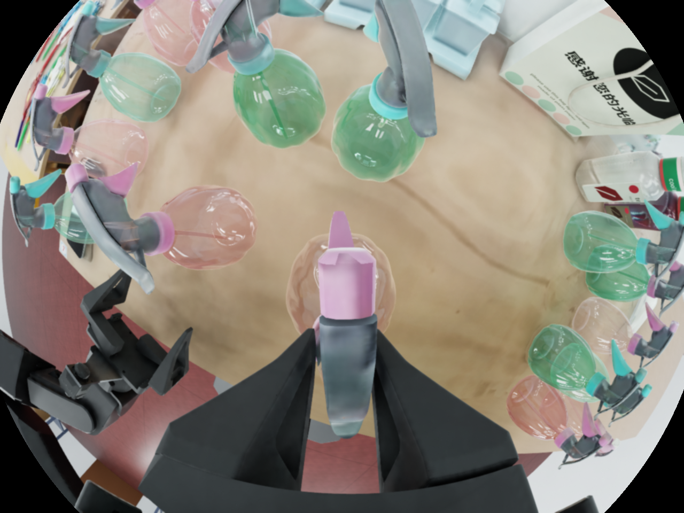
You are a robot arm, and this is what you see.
the clear plastic bottle near (x=610, y=181)/the pink spray bottle near (x=528, y=398) farther from lens: the pink spray bottle
real distance the clear plastic bottle near (x=610, y=181) to the spot at pixel (x=355, y=423): 40.2 centimetres
distance camera to the green spray bottle near (x=294, y=92): 16.5 centimetres
measured distance the pink spray bottle near (x=528, y=398) to the green spray bottle near (x=294, y=92): 46.9 centimetres
